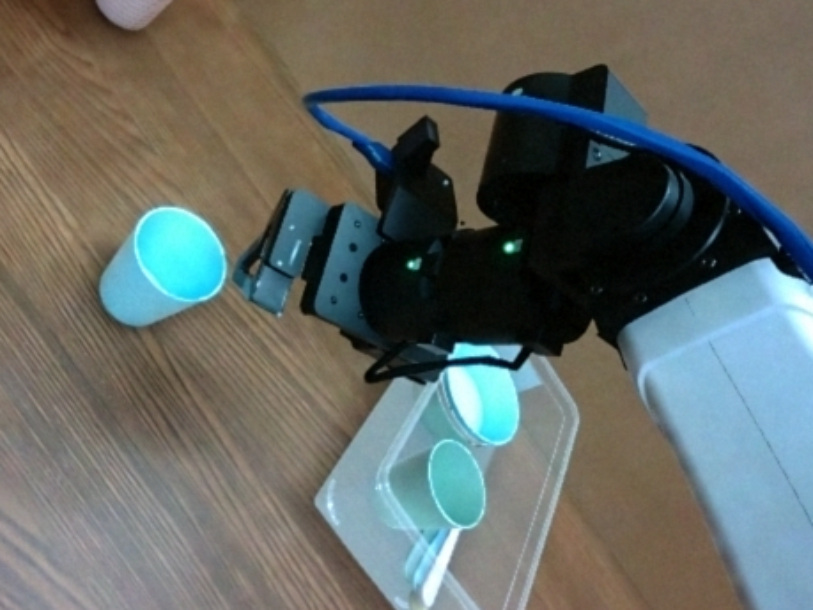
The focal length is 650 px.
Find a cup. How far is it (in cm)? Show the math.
Location: (165, 263)
Edge pixels: (115, 318), (207, 227)
Size in the image = sqrt((207 - 115)^2 + (318 - 227)^2) = 129 px
Actual size: about 10.1 cm
Depth = focal length * actual size / size in the image = 650 * 10.1 / 129 = 50.9 cm
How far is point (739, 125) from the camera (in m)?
0.594
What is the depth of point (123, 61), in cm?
63.7
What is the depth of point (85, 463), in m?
0.461
